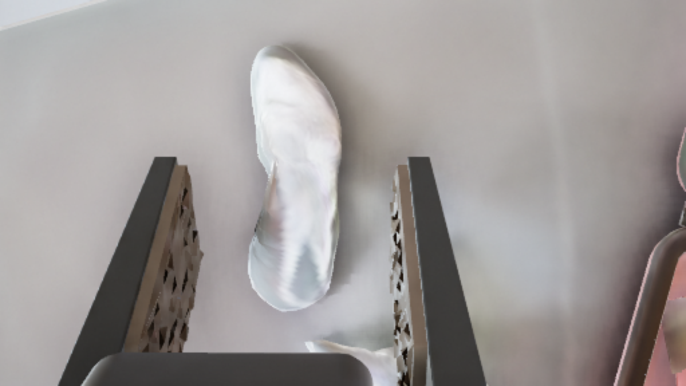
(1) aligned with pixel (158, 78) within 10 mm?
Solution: No.
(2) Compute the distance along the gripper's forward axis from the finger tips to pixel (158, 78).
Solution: Approx. 34 mm.
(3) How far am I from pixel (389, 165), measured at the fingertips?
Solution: Approx. 28 mm.
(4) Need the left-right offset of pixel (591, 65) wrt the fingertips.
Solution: 64 mm to the right.
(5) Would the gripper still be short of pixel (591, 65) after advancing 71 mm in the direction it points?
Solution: No.
